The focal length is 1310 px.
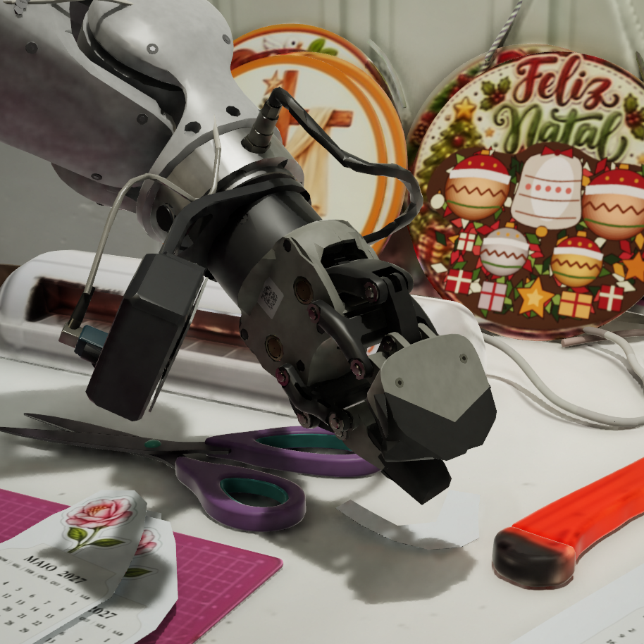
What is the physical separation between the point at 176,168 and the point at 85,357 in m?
0.110

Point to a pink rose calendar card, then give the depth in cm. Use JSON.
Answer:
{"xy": [61, 552], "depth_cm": 60.5}

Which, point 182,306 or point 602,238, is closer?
point 182,306

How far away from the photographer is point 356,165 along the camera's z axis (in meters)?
0.578

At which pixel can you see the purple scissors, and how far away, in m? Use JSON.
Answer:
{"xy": [207, 489], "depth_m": 0.668}

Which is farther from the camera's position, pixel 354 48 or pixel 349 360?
pixel 354 48

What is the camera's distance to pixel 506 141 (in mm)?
924

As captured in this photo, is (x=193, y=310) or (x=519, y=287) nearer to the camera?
(x=193, y=310)

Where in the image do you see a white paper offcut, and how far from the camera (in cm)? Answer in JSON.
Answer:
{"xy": [457, 524], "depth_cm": 64.5}

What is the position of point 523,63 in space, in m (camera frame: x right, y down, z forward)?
(0.142, -0.182, 0.919)

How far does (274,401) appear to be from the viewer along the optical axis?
2.594 feet

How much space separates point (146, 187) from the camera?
0.611 m

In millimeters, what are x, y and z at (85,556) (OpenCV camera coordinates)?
(-108, 108, 600)

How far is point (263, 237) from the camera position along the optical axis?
0.592 m

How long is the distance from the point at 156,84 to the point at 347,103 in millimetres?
368

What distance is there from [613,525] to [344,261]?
186 millimetres

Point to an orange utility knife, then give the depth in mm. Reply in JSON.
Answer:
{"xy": [608, 493], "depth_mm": 643}

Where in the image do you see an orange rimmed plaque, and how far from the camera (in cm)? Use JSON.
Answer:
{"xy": [389, 129], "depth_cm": 95.8}

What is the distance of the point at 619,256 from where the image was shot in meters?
0.887

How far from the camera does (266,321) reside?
0.605 metres

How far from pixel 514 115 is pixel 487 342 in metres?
0.184

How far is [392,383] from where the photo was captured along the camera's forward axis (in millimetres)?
543
